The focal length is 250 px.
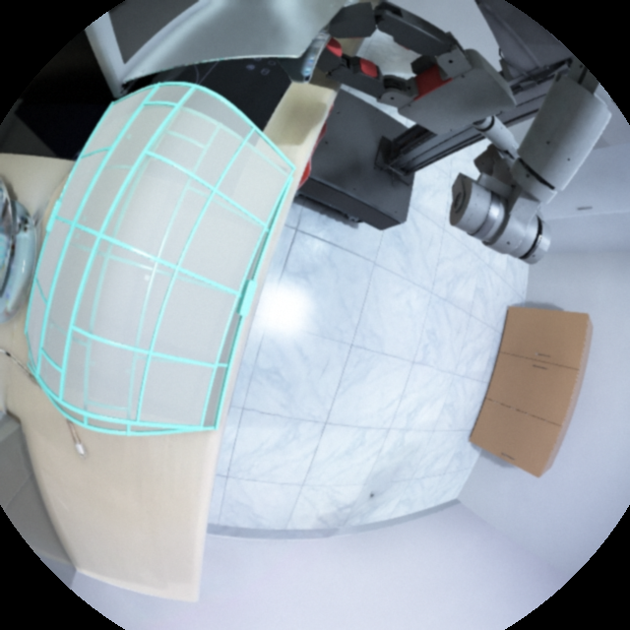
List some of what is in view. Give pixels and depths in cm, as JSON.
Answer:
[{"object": "teal gridded panel", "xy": [169, 157], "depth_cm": 15.5}]

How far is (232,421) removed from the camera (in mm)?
1181

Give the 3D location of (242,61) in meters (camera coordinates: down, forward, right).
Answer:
(-0.361, 0.220, -0.103)

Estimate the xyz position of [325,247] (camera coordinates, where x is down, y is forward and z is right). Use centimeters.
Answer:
(-34.6, 126.9, 5.3)

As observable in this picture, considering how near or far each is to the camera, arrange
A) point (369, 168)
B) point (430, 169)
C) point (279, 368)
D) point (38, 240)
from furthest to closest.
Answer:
1. point (430, 169)
2. point (279, 368)
3. point (369, 168)
4. point (38, 240)

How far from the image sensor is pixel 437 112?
0.927 feet

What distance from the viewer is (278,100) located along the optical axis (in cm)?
24.7

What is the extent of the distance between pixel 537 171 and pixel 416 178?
154.9 centimetres

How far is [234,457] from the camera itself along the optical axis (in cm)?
119.5

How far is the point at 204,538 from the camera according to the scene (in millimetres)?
269

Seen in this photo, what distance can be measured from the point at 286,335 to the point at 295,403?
37.2 centimetres

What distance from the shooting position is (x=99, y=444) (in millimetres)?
211

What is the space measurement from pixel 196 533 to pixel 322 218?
4.332 feet

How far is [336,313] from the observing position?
1.32 metres

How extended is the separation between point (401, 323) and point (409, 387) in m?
0.44

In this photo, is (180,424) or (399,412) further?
(399,412)

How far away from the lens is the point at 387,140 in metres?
0.87
